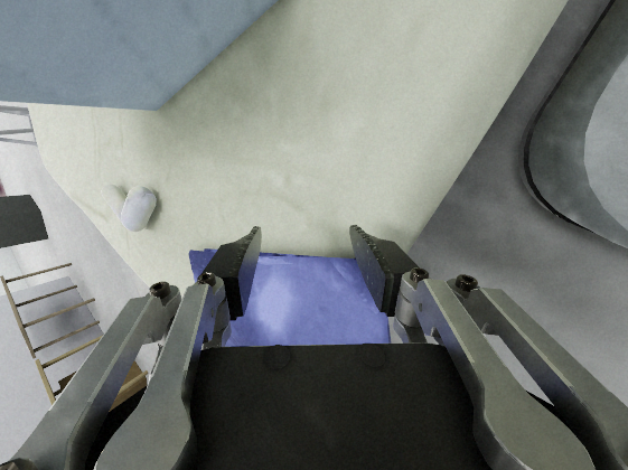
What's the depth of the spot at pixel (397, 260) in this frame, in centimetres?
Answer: 9.1
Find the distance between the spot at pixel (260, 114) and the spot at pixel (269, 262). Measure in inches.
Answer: 5.8
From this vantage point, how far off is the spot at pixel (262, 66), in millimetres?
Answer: 190
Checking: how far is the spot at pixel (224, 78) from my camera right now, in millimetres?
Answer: 215
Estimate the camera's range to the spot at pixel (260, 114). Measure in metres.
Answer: 0.206
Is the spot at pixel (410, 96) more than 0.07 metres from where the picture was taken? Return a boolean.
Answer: True
